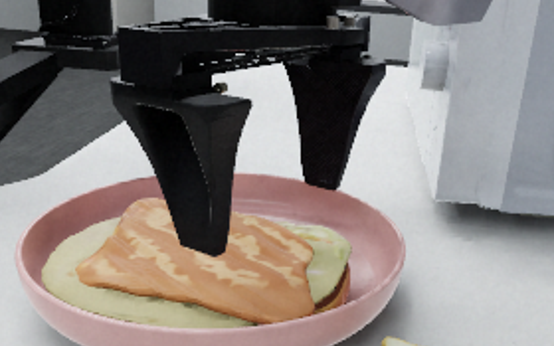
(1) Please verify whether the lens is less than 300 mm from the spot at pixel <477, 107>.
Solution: No
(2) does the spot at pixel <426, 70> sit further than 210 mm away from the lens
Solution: Yes
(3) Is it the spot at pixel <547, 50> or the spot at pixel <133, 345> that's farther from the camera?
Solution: spot at pixel <547, 50>
